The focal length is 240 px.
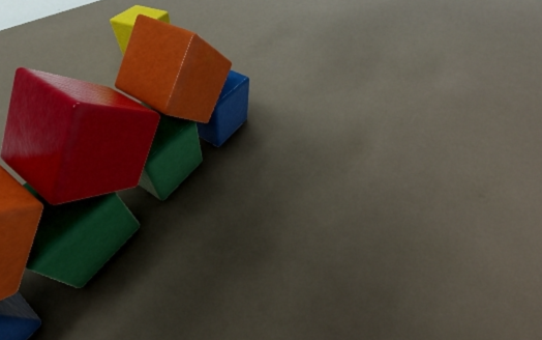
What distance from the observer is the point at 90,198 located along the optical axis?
0.392 feet

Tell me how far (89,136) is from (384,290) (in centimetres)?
18.7

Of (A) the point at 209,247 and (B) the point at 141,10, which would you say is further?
(B) the point at 141,10

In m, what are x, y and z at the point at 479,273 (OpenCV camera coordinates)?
(0.131, 0.065, 0.183)

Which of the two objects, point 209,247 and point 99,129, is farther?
point 209,247

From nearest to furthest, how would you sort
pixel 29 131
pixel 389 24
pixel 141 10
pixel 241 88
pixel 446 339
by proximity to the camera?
pixel 29 131 < pixel 446 339 < pixel 241 88 < pixel 141 10 < pixel 389 24

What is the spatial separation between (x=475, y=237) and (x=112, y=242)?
249 mm

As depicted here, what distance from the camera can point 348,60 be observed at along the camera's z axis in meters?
0.325

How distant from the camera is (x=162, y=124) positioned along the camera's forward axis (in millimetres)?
156

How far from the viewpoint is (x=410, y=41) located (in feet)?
1.222

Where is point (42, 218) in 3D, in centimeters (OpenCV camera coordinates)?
(-11.9, 2.5, 11.0)

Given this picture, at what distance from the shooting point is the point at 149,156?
0.460ft

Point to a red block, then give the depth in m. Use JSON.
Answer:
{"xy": [60, 130], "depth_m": 0.087}

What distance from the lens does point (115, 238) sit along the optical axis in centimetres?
14.3

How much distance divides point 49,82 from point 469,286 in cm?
26.0

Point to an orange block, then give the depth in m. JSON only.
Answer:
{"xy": [159, 80], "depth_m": 0.128}

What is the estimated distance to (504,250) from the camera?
0.196 metres

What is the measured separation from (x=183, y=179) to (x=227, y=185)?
0.116ft

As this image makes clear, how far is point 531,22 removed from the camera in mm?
453
